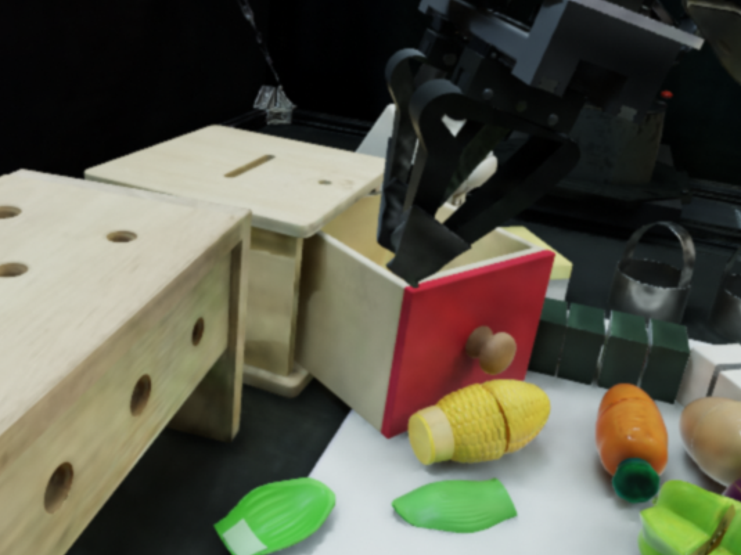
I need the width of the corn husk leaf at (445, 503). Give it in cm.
2.6 centimetres
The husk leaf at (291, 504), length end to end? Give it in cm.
5.5 centimetres
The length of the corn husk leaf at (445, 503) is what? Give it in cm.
5.7 centimetres
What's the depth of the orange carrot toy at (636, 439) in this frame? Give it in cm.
36.6 centimetres
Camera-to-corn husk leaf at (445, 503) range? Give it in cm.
34.4 centimetres
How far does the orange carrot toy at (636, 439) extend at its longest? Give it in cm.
5.3 centimetres
